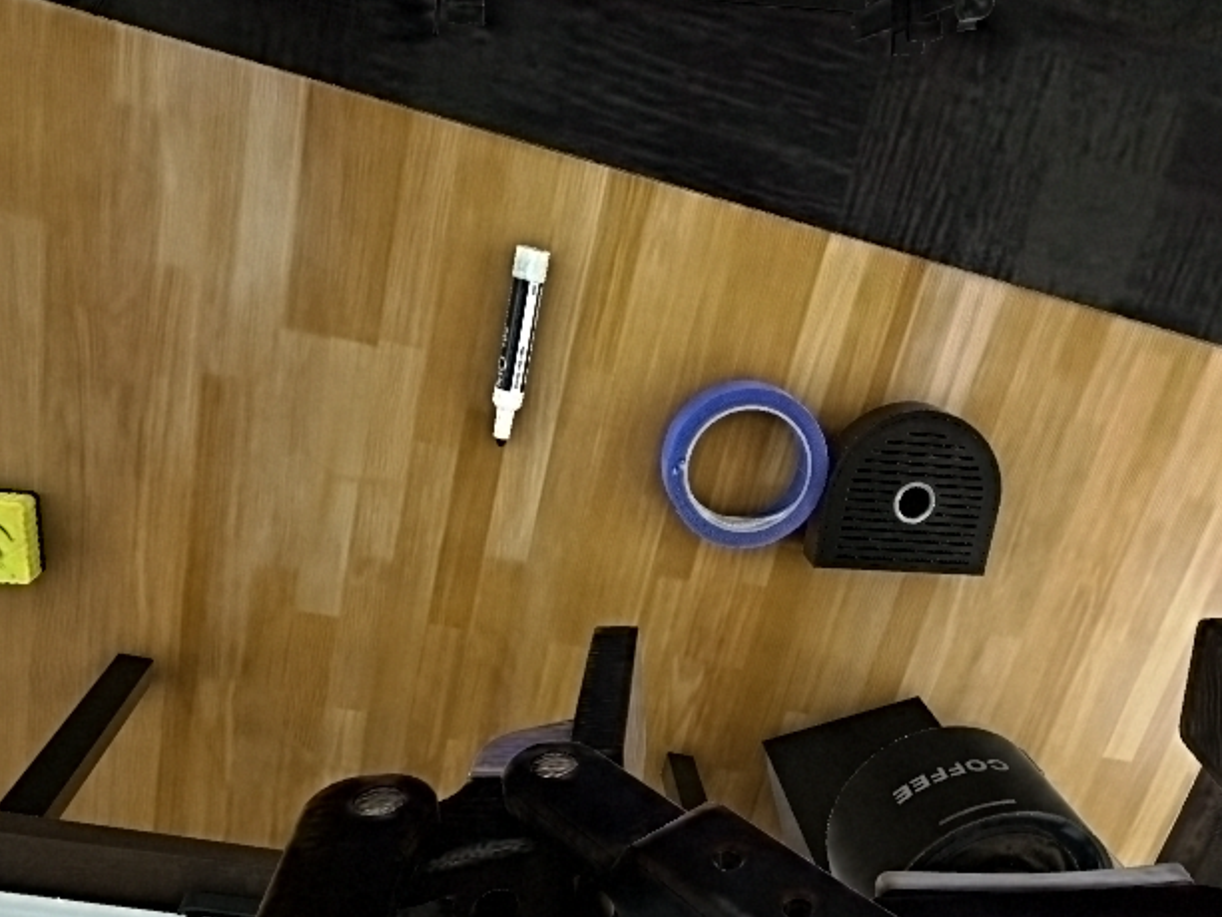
Q: Tell me if the blue tape roll would slide into a 18cm opening without touching the sides.
A: yep
Q: Need depth of the drip tray at column 834, row 527 from the camera. A rough figure will do. Use a full sentence.
A: The distance from the camera to the drip tray at column 834, row 527 is 65cm.
Q: Which lies at a shorter distance from the camera: the black stand at column 72, row 856 or the blue tape roll? Use a full sentence.
A: Between the black stand at column 72, row 856 and the blue tape roll, the one more in the foreground is the black stand.
